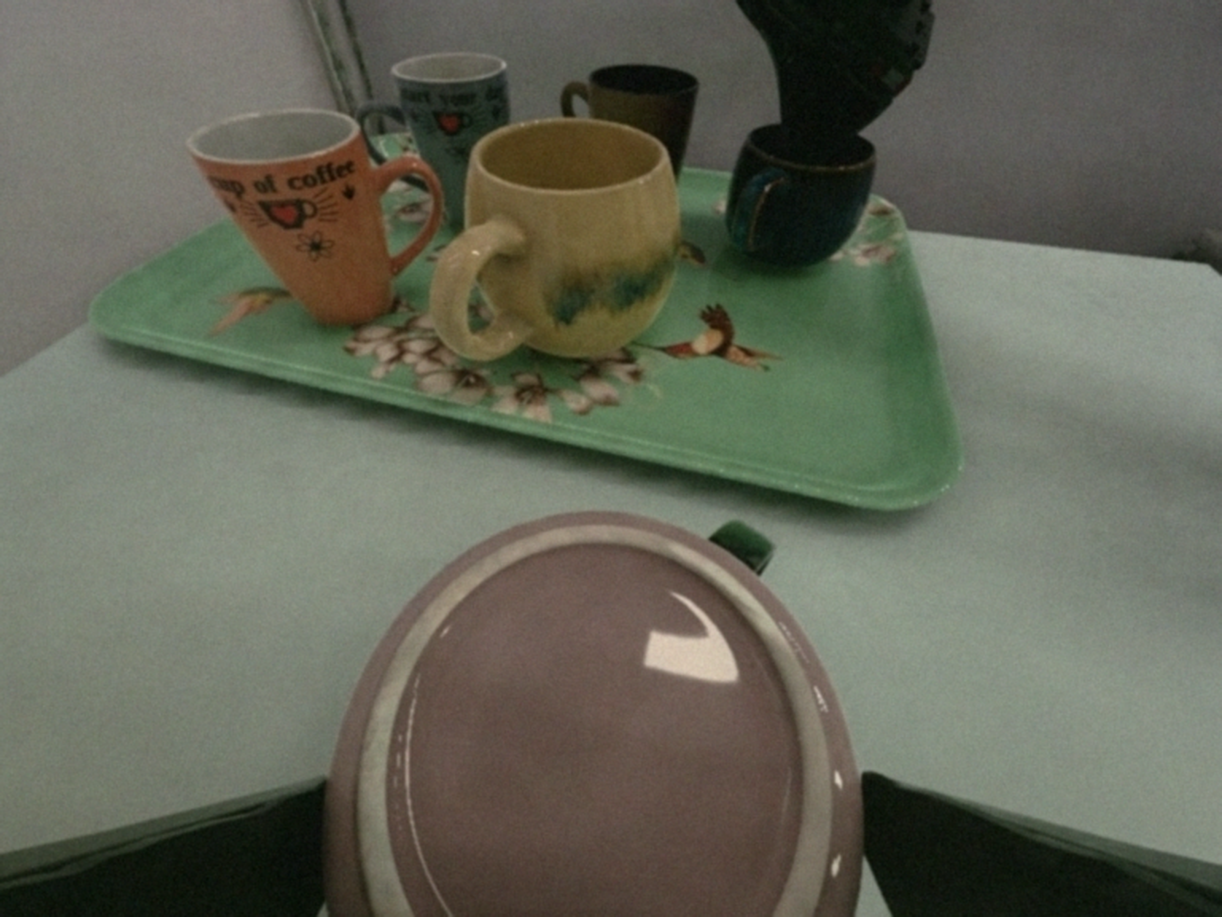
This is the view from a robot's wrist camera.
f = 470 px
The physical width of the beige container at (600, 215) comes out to 99 millimetres.
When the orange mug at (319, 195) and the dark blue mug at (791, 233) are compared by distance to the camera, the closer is the orange mug.
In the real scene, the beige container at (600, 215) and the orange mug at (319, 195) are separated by 130 millimetres, point to point.
